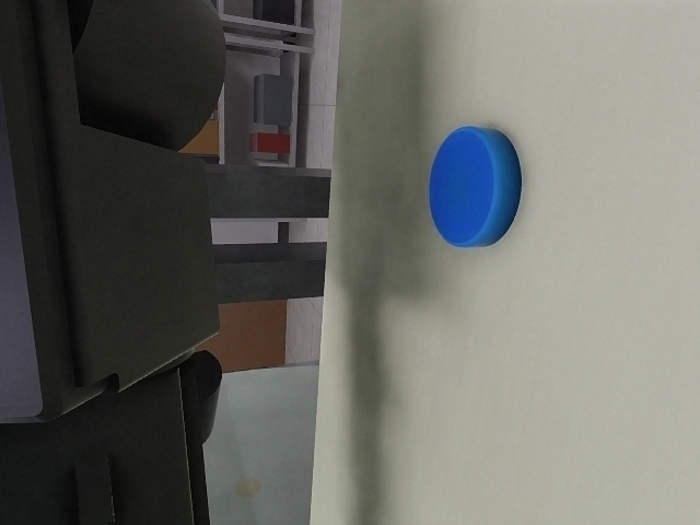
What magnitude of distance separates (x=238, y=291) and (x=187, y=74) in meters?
0.345

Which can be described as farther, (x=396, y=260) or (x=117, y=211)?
(x=396, y=260)

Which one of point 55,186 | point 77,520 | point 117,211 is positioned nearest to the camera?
point 55,186

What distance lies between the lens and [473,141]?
13.1cm

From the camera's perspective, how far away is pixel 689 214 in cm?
8.4

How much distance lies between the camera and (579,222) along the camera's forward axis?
0.353ft

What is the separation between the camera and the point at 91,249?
0.420 ft

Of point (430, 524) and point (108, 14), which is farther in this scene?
point (430, 524)

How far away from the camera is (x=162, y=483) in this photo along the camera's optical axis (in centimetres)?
17.3

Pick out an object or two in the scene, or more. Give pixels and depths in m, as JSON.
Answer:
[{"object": "blue valve cap", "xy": [490, 161], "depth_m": 0.124}]

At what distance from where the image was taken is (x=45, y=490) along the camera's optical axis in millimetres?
156

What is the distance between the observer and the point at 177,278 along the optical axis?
0.173 meters

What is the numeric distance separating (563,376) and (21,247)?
5.36 inches

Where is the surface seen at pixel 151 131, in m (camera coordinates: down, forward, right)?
(-0.051, 0.185, -0.078)

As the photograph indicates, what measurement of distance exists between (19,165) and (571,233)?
133mm

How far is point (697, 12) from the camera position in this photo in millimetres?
81

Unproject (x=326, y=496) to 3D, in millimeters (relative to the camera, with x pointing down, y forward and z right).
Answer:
(156, 308, -15)

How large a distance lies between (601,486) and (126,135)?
0.187m
